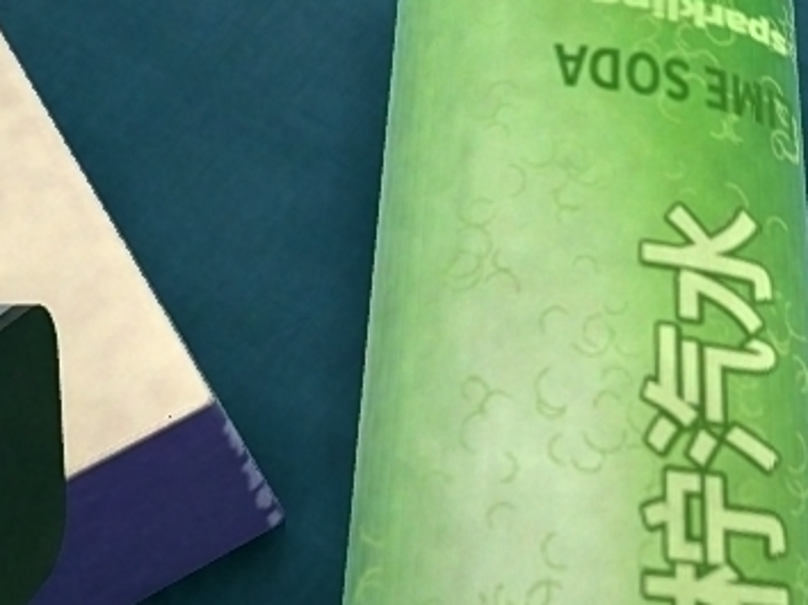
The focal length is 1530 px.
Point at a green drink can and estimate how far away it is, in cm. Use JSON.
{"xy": [523, 307], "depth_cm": 16.7}
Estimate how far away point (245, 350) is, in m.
0.224
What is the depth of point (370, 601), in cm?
16.2
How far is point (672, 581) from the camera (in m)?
0.153
